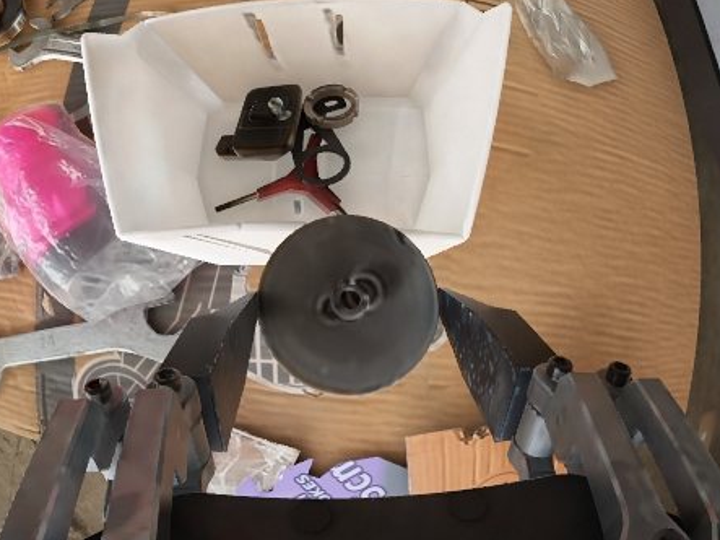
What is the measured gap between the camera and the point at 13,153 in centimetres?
19.2

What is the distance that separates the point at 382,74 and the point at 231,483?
13.13 inches

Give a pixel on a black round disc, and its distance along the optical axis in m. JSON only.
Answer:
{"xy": [356, 330], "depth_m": 0.124}

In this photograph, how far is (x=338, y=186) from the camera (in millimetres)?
265

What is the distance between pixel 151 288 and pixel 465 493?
0.882 ft

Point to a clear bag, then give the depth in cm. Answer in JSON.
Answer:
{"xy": [571, 47], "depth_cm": 30.5}

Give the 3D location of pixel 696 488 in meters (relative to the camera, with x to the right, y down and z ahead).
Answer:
(0.044, 0.026, 0.033)

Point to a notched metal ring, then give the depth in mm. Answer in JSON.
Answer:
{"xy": [340, 119], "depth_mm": 251}

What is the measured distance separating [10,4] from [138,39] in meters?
0.272

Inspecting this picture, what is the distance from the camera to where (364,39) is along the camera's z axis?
0.712 ft

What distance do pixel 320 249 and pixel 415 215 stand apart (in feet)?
0.484

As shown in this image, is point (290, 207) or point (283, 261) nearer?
point (283, 261)

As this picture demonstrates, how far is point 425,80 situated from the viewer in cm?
25.2

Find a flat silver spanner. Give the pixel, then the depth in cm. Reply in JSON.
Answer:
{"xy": [135, 332], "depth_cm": 27.3}

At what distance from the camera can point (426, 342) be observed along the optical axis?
0.419 ft

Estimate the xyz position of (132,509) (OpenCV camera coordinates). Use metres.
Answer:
(-0.023, 0.025, 0.031)

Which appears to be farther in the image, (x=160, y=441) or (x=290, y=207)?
(x=290, y=207)

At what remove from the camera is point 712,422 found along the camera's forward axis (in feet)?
1.227

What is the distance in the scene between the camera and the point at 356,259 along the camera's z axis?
12.9 centimetres

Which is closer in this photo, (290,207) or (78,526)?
(290,207)

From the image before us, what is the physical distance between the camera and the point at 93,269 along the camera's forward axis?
9.00 inches
